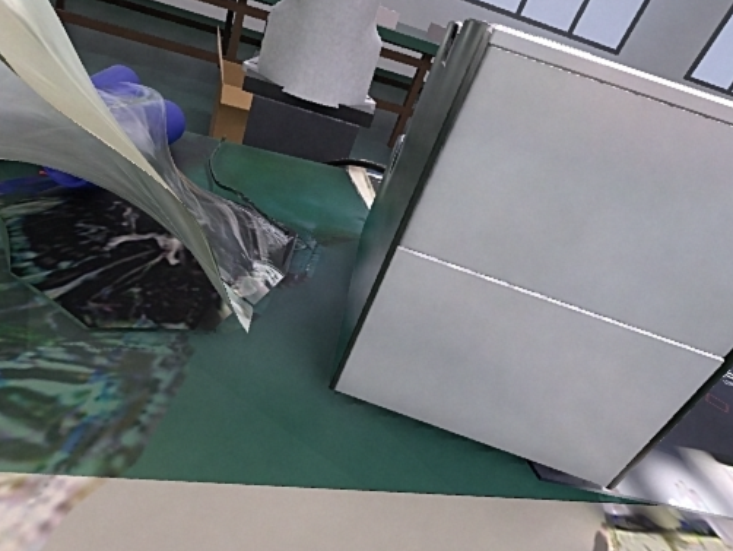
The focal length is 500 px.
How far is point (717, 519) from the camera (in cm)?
22.5
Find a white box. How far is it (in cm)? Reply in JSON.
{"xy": [559, 183], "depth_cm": 15.7}
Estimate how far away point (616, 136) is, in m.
0.148
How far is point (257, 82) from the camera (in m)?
0.622
